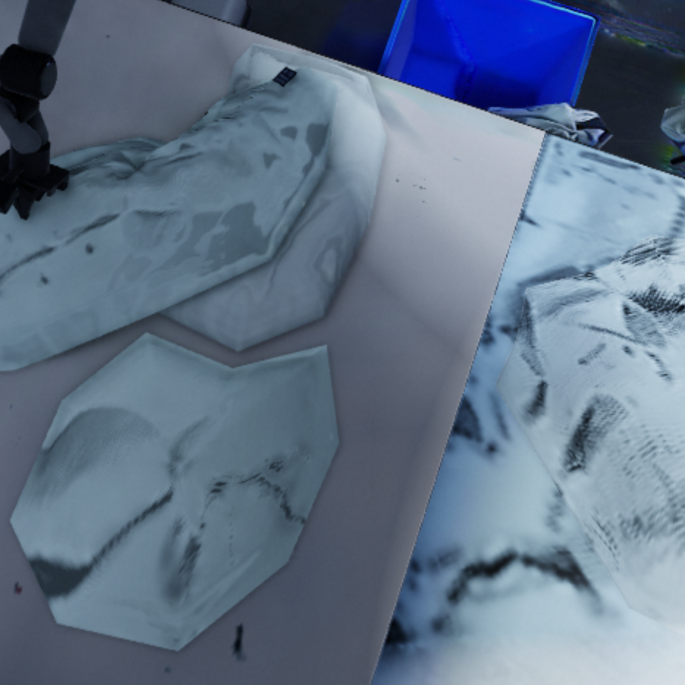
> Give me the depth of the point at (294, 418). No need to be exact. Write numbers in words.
one hundred thirty-three centimetres
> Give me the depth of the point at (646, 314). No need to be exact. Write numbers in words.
one hundred thirty-eight centimetres
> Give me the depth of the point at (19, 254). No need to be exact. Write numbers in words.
one hundred thirty centimetres
